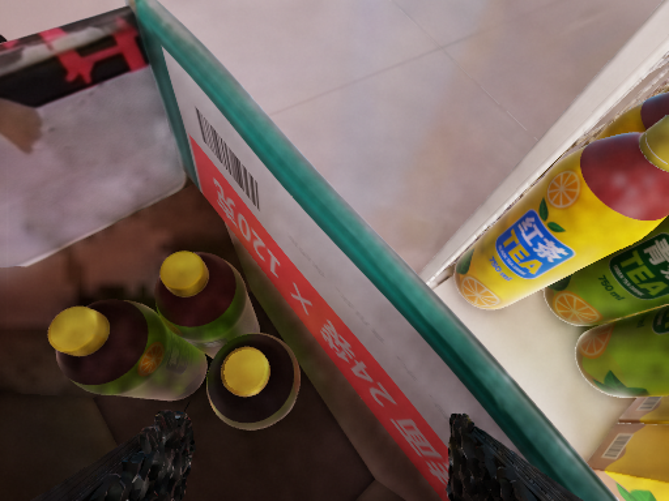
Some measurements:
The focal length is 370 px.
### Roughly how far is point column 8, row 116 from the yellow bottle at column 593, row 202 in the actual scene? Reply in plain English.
About 307 mm, straight-line.

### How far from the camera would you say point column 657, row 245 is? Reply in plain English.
Somewhere near 284 mm.

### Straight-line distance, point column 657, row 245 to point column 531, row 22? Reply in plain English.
approx 800 mm

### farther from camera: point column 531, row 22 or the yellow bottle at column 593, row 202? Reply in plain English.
Point column 531, row 22 is farther.

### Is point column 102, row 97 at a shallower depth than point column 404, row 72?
yes

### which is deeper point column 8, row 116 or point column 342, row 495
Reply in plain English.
I think point column 342, row 495.

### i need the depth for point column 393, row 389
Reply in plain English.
Somewhere near 149 mm.

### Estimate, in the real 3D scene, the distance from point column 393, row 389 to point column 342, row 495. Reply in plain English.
That's roughly 359 mm.

